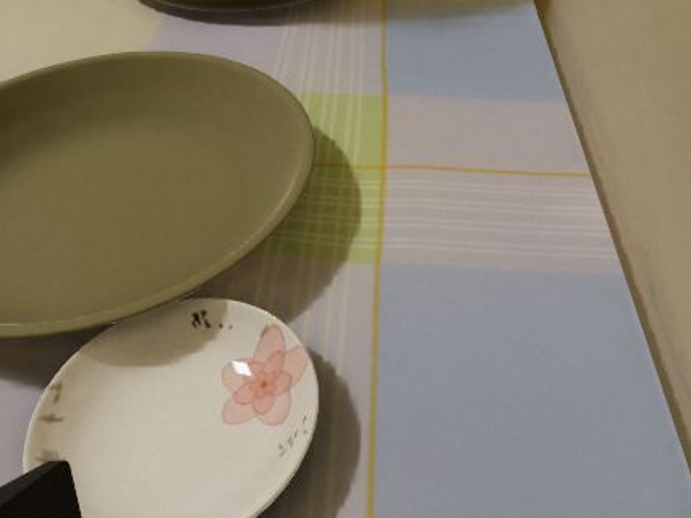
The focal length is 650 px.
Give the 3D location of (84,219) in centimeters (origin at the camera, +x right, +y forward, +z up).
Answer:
(-13.1, 34.2, 2.3)

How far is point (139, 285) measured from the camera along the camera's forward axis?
1.016 ft

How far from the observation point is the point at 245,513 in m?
0.217

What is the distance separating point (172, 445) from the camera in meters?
0.250

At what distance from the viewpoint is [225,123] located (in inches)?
15.17

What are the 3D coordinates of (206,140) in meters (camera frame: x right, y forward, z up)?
(-0.080, 0.384, 0.073)

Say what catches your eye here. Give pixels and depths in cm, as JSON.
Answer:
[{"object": "large shallow dish", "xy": [136, 178], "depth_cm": 36.2}, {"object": "small white floral saucer", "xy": [180, 470], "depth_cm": 24.3}]

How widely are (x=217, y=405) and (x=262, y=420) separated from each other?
0.020 m

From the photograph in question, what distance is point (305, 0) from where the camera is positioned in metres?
0.501

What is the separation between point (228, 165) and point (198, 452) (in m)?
0.172

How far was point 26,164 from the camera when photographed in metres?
0.376

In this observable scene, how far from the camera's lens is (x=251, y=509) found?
0.217 m

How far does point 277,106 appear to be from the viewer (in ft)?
1.173

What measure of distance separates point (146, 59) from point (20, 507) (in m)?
0.343
